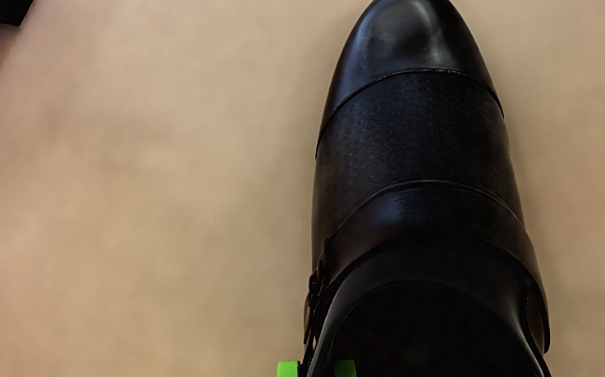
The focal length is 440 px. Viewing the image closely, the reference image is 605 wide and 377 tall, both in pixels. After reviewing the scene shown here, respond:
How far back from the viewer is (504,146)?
6.42 inches

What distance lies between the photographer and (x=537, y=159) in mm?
219

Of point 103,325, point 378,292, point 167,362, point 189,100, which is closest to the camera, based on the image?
point 378,292

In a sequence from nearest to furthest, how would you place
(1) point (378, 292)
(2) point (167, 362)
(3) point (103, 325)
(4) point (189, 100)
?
(1) point (378, 292) < (2) point (167, 362) < (3) point (103, 325) < (4) point (189, 100)

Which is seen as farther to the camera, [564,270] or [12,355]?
[12,355]

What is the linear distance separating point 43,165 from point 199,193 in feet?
0.427

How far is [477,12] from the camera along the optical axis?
0.823ft

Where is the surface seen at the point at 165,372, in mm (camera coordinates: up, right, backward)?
(-105, -78, -251)

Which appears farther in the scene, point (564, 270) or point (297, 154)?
point (297, 154)

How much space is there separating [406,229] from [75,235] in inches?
9.89

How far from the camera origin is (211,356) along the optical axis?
0.804ft

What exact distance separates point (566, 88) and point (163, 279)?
0.806ft

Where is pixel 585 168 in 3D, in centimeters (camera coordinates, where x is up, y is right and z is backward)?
(1.0, 13.7, -21.0)

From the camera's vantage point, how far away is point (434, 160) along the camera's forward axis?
14.7cm

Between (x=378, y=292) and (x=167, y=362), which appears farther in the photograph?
(x=167, y=362)

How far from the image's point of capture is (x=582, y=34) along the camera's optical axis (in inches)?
9.00

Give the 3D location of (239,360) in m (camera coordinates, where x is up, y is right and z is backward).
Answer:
(-0.094, -0.034, -0.239)

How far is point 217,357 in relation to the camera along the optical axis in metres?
0.244

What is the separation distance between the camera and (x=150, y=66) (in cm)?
31.7

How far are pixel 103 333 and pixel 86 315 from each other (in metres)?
0.017

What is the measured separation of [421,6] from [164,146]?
0.179 m

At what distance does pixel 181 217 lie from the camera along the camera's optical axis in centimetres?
27.6
